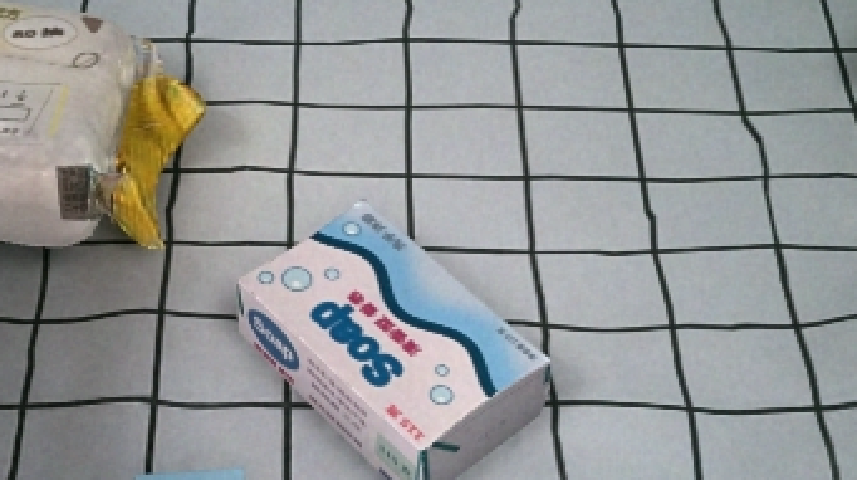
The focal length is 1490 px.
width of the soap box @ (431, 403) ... 3 inches
